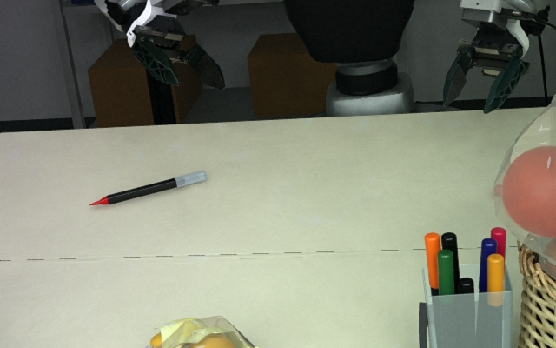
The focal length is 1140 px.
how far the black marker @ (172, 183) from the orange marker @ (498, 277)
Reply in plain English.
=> I'd say 0.61 m.
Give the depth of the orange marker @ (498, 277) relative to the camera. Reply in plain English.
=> The orange marker @ (498, 277) sits about 0.85 m away.
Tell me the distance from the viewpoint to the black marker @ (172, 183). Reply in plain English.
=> Approximately 1.39 m.
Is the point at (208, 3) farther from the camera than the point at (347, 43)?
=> No
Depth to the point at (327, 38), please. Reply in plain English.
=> Depth: 1.66 m.
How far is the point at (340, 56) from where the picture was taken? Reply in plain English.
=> Maybe 1.67 m.
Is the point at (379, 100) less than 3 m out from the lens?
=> Yes
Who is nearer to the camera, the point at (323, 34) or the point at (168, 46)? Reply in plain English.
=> It looks like the point at (168, 46) is nearer.
